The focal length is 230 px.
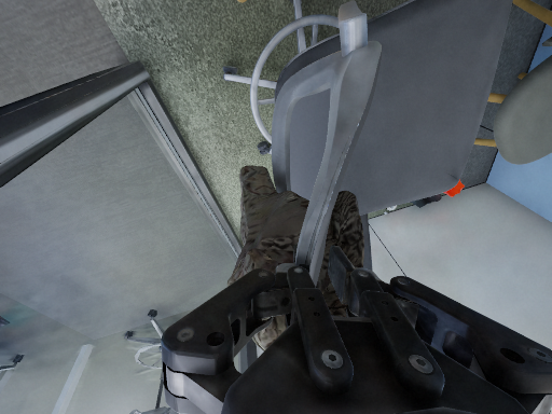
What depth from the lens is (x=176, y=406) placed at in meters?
0.077

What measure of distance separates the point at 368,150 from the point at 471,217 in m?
1.515

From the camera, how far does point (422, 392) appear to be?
0.202ft

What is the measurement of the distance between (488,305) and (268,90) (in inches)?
61.03

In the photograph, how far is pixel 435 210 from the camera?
1708mm

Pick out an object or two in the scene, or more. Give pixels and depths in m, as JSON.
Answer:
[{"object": "office chair", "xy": [390, 120], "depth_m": 0.533}]

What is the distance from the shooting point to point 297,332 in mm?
84

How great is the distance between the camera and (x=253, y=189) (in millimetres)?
371

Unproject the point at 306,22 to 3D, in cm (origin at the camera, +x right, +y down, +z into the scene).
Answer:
(10.4, -62.6, 79.1)

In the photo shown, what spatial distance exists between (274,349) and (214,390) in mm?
21

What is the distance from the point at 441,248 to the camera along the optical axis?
4.857ft

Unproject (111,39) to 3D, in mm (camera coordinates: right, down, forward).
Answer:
(-657, -670, 932)

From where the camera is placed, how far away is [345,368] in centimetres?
6.4

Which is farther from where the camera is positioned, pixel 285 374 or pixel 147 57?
pixel 147 57

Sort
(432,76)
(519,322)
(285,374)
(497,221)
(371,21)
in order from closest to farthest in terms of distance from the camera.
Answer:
(285,374) < (371,21) < (432,76) < (519,322) < (497,221)

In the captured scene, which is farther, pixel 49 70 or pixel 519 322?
pixel 519 322

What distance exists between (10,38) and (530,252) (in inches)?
104.10

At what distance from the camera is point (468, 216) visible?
1601 millimetres
